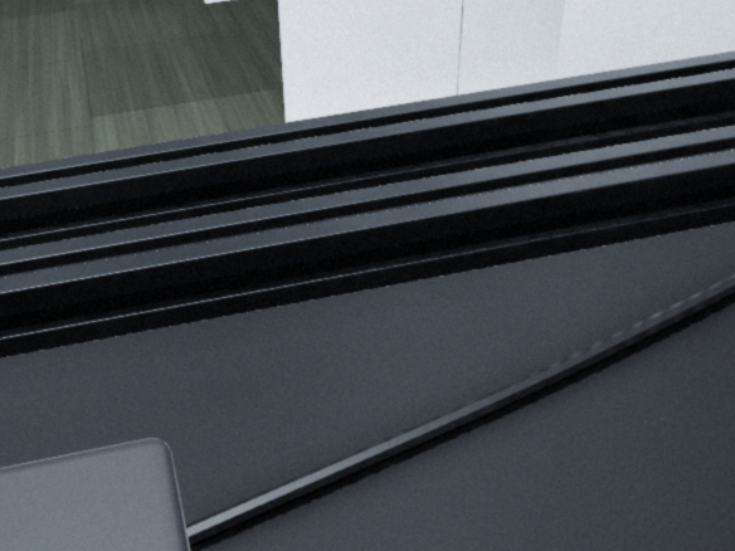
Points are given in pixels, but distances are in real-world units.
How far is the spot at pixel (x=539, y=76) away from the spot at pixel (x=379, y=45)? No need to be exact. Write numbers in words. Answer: forty-one centimetres
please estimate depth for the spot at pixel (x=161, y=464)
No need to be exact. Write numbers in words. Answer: seventeen centimetres
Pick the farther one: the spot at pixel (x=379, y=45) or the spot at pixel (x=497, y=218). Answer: the spot at pixel (x=379, y=45)
